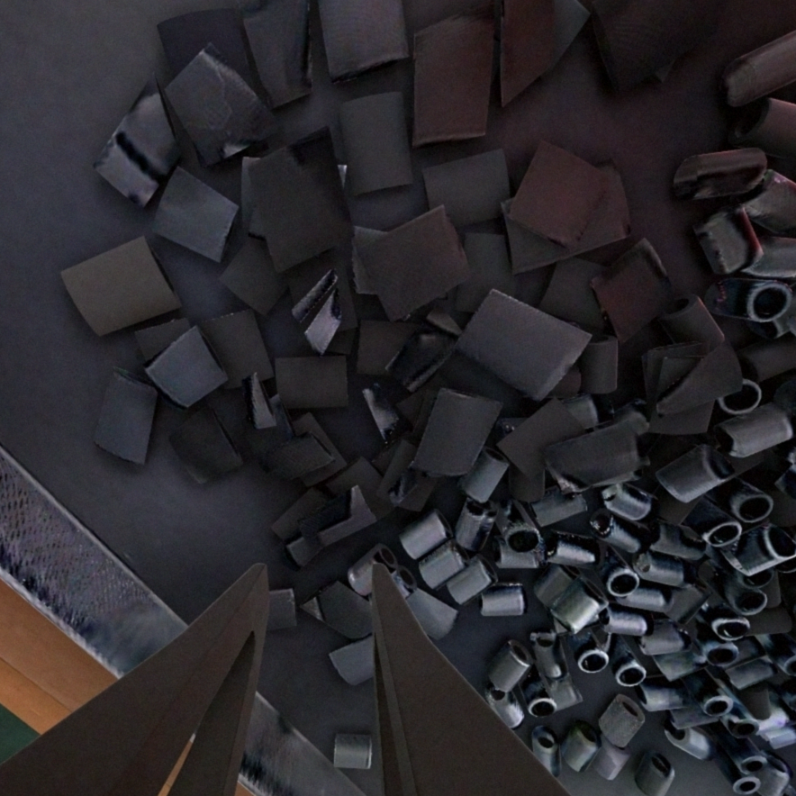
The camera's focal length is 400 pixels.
- required vertical fingertip shift to the small rectangular plate @ (411,357), wrist frame: 2in up
- the tube core @ (745,70) side relative to gripper (left/right): Right
- point (276,352) vs the hollow core @ (654,785) nearest fingers: Point (276,352)
- camera depth of the small rectangular plate @ (411,357): 6in
- forward distance from the gripper tips along the gripper's axis to the tube core @ (745,70): 2in
